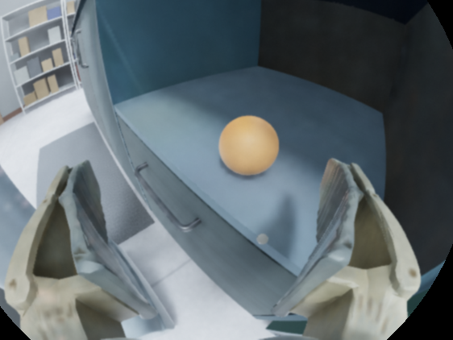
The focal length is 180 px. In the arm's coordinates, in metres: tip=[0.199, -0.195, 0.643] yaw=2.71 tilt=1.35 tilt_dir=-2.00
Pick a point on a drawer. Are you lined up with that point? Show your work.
Drawer: pixel (169, 198)
Going straight down, the gripper lands at: (210, 292)
Offset right in the picture: about -0.073 m
Offset up in the picture: about 0.118 m
Picture right, in the arm's axes = (cos(yaw), sin(yaw)) = (cos(2.71), sin(2.71)) = (-0.908, 0.418)
Picture up, in the arm's axes = (-sin(yaw), cos(yaw)) = (-0.418, -0.908)
Move = offset right * picture right + offset up * picture up = -0.073 * (-0.908, 0.418) + 0.118 * (-0.418, -0.908) = (0.017, -0.138) m
Goal = tip + move = (0.199, -0.195) + (0.017, -0.138) = (0.216, -0.333) m
Length of the move = sqrt(0.017^2 + (-0.138)^2) = 0.139 m
Lined up (within 0.02 m)? 0.139 >= 0.02, so no
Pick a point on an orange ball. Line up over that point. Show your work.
Orange ball: pixel (258, 149)
Going straight down, the gripper lands at: (210, 292)
Offset right in the picture: about 0.047 m
Offset up in the picture: about 0.054 m
Picture right, in the arm's axes = (cos(yaw), sin(yaw)) = (cos(2.71), sin(2.71)) = (-0.908, 0.418)
Picture up, in the arm's axes = (-sin(yaw), cos(yaw)) = (-0.418, -0.908)
Move = offset right * picture right + offset up * picture up = 0.047 * (-0.908, 0.418) + 0.054 * (-0.418, -0.908) = (-0.065, -0.029) m
Goal = tip + move = (0.199, -0.195) + (-0.065, -0.029) = (0.134, -0.224) m
Length of the move = sqrt((-0.065)^2 + (-0.029)^2) = 0.071 m
Lined up before moving (within 0.02 m)? 0.071 >= 0.02, so no
